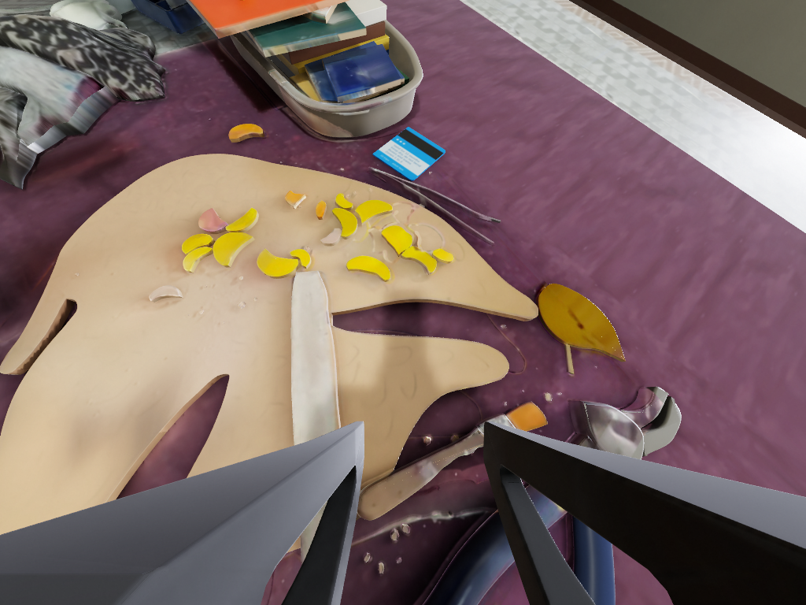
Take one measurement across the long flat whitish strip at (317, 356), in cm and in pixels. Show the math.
True size ~ 2.7 cm
Edges: (291, 358), (335, 356)
Size in pixels = sqrt((335 - 291)**2 + (358 - 356)**2) = 44 px
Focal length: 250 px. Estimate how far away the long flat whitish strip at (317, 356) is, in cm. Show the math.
Depth = focal length * true size / size in pixels = 250 * 2.7 / 44 = 15.3 cm
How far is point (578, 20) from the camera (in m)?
0.374
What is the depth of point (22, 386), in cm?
14.6
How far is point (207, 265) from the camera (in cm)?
18.2
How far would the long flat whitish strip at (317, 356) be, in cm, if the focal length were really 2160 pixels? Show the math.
Depth = focal length * true size / size in pixels = 2160 * 2.7 / 44 = 132.5 cm
